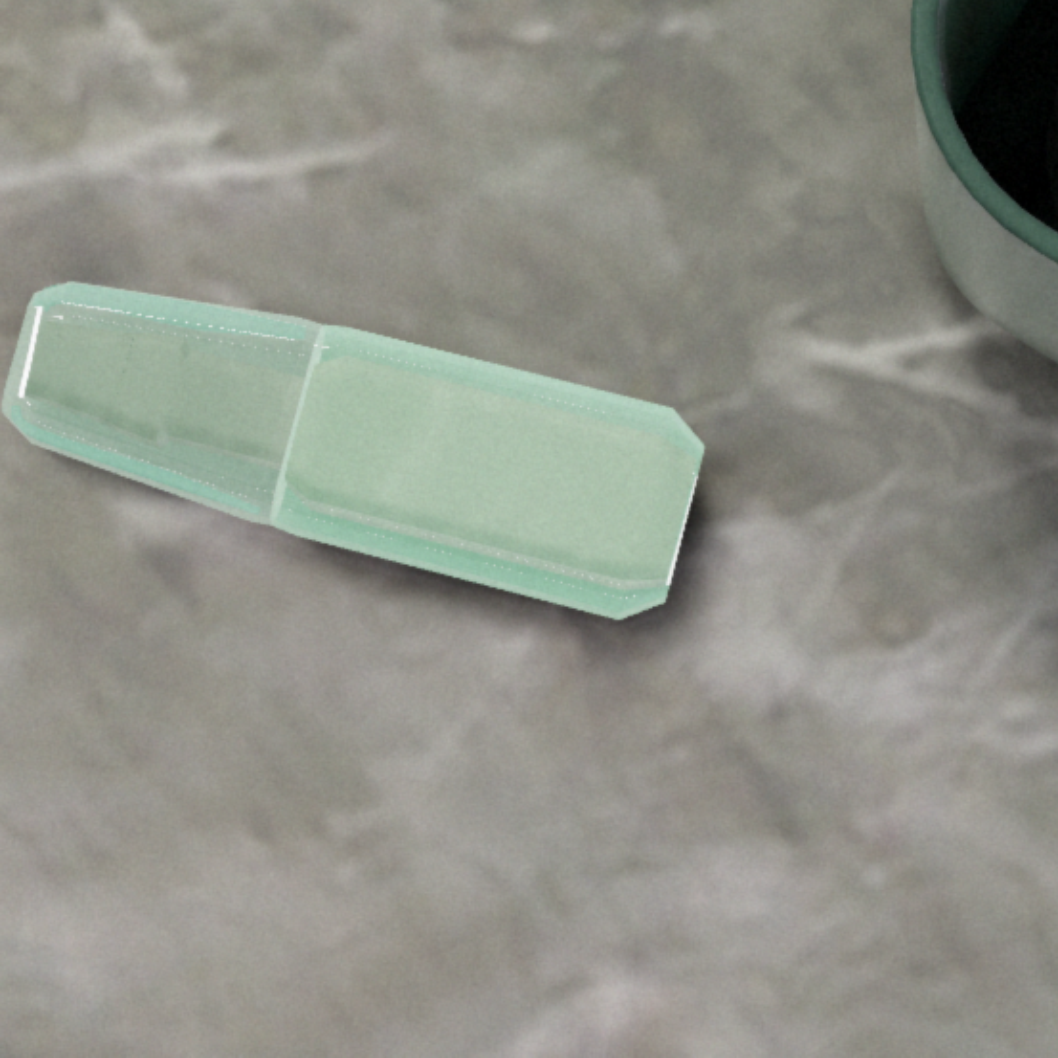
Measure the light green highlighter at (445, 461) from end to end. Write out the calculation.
Real span ≈ 4.9 cm
Endpoints: (293, 422), (684, 524)
Span in pixels = sqrt((684 - 293)^2 + (524 - 422)^2) = 404 px
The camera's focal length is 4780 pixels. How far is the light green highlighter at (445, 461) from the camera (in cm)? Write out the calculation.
Distance from the camera = focal length * real span / span in pixels = 4780 * 4.9 / 404 = 58.0 cm
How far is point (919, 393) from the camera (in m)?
0.602
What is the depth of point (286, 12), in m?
0.605
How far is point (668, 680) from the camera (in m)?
0.595
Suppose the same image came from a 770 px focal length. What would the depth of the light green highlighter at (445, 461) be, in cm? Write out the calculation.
Distance from the camera = focal length * real span / span in pixels = 770 * 4.9 / 404 = 9.3 cm
